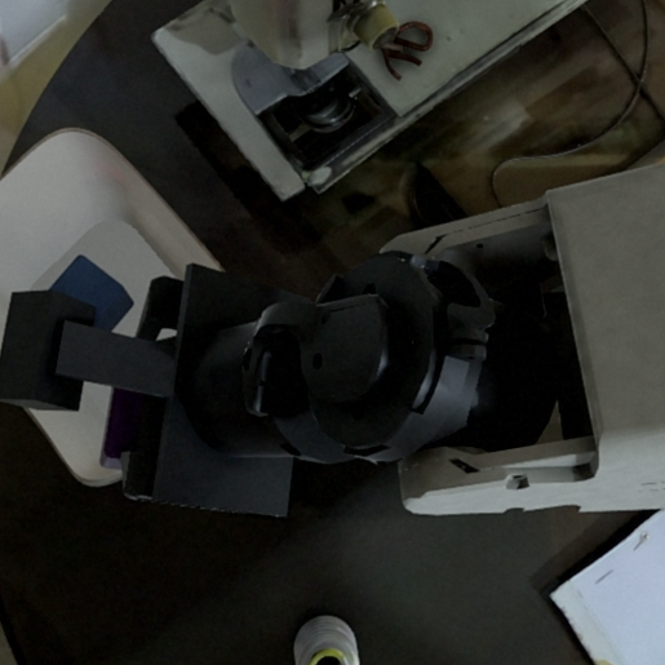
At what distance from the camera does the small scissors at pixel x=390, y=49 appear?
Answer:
67.6 cm
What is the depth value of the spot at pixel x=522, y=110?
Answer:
75.6 cm
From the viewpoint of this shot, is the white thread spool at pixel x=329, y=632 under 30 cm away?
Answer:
no
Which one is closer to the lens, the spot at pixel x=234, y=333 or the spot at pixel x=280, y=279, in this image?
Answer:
the spot at pixel x=234, y=333
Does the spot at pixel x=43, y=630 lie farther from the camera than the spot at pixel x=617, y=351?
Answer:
yes
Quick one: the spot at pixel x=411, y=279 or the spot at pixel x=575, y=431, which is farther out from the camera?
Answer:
the spot at pixel x=575, y=431
